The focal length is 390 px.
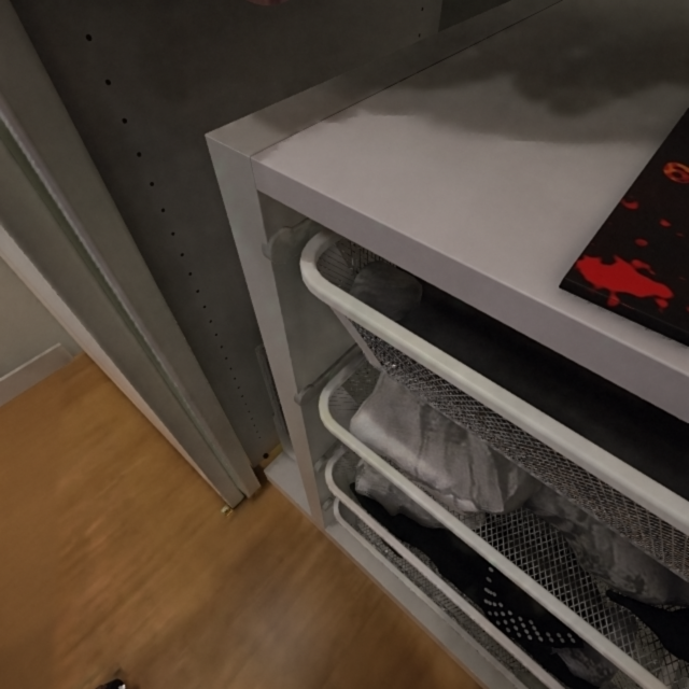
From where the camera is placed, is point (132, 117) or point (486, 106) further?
point (132, 117)

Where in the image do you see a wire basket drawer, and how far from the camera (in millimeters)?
[339, 408], 441 millimeters

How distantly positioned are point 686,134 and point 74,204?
0.420m

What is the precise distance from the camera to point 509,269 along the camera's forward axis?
5.98 inches

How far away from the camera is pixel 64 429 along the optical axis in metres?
1.063

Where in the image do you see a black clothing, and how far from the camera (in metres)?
[674, 628], 0.339 metres

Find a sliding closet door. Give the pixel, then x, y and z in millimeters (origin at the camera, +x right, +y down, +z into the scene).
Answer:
(54, 286), at (-266, -53, 361)

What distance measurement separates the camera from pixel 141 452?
3.351 ft

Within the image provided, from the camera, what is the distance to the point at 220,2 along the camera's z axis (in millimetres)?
382

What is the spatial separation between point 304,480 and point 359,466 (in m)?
0.124

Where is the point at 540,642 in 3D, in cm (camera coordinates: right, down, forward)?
(23.1, 35.0, 46.4)

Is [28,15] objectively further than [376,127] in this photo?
Yes

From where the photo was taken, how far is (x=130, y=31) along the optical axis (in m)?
0.341

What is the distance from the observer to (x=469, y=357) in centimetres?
26.4

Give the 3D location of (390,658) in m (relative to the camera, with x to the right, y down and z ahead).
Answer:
(0.089, 0.608, 0.764)

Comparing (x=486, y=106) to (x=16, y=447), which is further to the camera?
(x=16, y=447)

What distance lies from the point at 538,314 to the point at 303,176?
127 mm

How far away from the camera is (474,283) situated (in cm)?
15.7

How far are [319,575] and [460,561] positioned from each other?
16.96 inches

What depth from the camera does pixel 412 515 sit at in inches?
21.69
